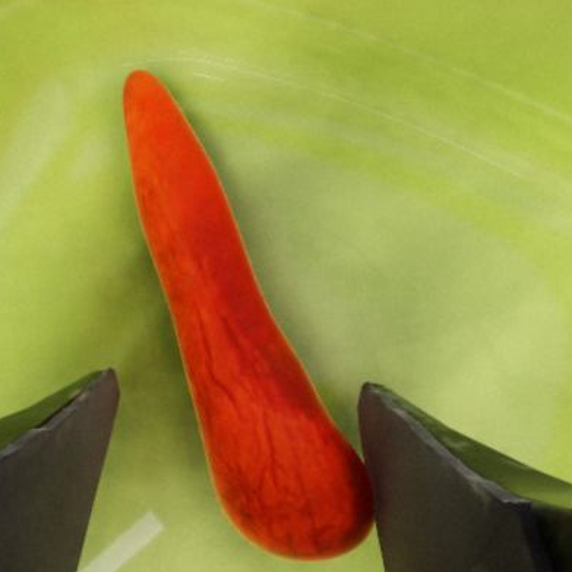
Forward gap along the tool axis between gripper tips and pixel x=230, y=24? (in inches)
3.4 inches
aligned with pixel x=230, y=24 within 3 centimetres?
No
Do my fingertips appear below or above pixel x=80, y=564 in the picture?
Above
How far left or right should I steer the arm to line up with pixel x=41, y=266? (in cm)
Left by 5.9 centimetres
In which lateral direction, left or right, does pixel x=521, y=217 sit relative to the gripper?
Right
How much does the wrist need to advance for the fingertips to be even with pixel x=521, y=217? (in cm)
6.3 centimetres
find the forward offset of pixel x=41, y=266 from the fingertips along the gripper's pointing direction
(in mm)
32 millimetres
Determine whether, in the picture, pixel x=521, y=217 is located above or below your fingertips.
Above
